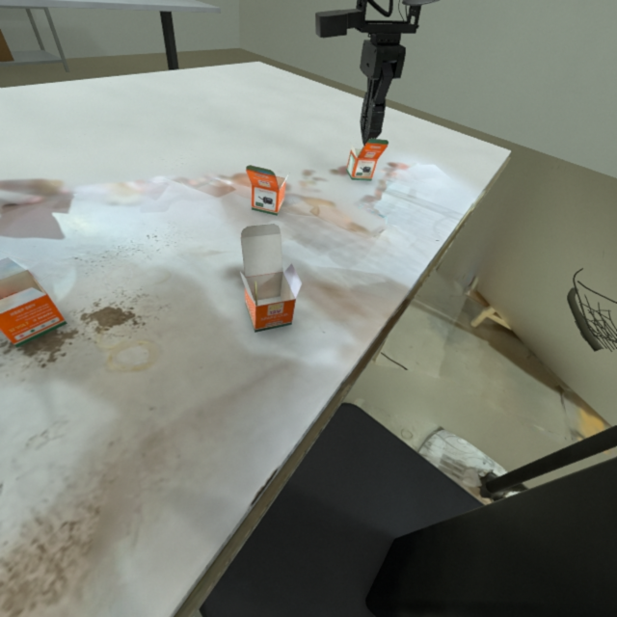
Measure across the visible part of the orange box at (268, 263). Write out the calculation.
Real span: about 12.3 cm
Opposite edges: (262, 224), (278, 327)
Apparent span = sqrt((278 - 262)^2 + (327 - 224)^2) = 104 px
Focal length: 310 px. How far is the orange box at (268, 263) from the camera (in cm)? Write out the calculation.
Distance = focal length * real span / apparent span = 310 * 12.3 / 104 = 36.7 cm
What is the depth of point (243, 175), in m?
0.637
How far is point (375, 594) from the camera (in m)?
0.610
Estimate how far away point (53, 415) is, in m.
0.285
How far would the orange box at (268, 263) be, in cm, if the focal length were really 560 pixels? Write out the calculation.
Distance = focal length * real span / apparent span = 560 * 12.3 / 104 = 66.2 cm
